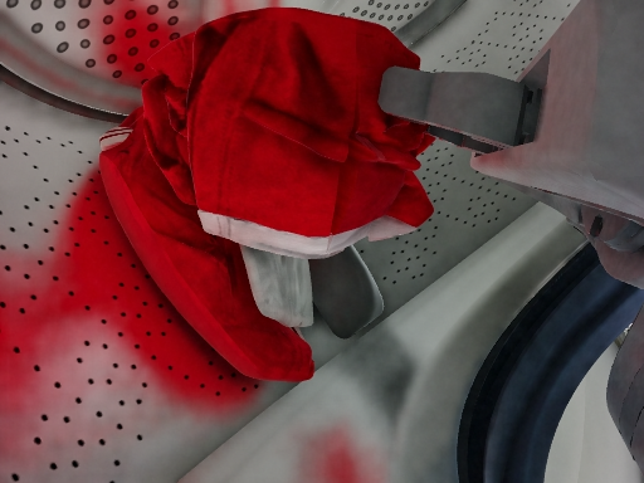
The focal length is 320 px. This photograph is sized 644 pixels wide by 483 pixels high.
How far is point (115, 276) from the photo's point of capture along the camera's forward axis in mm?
145

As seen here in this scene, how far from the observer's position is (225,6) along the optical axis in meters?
0.174

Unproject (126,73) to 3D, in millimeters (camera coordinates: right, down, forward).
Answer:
(-151, -129, 190)

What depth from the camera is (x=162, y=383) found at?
5.25 inches

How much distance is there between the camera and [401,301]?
0.282 m

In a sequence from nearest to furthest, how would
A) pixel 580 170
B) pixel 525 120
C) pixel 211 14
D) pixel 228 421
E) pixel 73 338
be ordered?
pixel 580 170, pixel 525 120, pixel 73 338, pixel 228 421, pixel 211 14

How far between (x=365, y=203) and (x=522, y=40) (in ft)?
1.087

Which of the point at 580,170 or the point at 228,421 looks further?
the point at 228,421

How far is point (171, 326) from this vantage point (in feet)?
0.524

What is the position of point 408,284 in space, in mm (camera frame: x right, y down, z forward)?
(81, 41, 290)

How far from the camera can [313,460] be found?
0.356 feet

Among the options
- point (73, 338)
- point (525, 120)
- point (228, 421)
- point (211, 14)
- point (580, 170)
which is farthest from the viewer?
point (211, 14)

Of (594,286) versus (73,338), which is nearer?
(73,338)

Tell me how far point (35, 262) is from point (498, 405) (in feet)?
0.841

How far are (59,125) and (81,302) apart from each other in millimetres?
129

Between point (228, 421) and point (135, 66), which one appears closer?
point (228, 421)

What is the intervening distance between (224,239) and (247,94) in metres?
0.082

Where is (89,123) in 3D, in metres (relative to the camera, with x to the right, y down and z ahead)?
(-0.172, -0.087, 0.182)

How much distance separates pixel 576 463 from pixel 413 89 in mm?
1620

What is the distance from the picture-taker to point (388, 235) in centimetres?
17.1

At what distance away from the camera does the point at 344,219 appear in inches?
5.35

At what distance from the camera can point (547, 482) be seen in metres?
0.640

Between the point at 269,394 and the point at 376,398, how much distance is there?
0.239 feet
